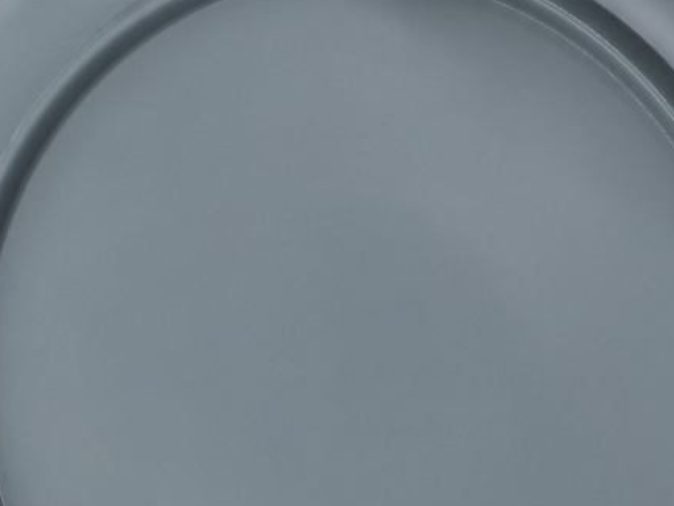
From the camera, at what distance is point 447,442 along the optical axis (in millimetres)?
386

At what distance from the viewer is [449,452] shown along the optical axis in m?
0.386

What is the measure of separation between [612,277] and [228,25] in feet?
0.197

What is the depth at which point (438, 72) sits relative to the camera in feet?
1.268

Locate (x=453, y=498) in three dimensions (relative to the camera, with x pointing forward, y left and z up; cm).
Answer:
(38.6, -1.5, -3.1)

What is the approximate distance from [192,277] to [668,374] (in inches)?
2.52

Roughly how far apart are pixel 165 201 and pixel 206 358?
2.1 centimetres

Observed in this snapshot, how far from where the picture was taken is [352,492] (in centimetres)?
39.1

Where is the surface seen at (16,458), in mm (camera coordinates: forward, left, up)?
(410, 42, -27)

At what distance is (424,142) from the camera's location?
38.7 cm

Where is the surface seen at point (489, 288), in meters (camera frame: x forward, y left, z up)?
(0.384, -0.019, -0.004)

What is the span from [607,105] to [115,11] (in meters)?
0.068

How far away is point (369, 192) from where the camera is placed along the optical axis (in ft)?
1.278

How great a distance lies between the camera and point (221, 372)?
398 millimetres

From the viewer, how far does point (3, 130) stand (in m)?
0.410

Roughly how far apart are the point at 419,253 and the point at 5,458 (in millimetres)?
65

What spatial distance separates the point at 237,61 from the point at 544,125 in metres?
0.042

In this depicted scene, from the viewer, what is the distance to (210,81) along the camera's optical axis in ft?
1.305
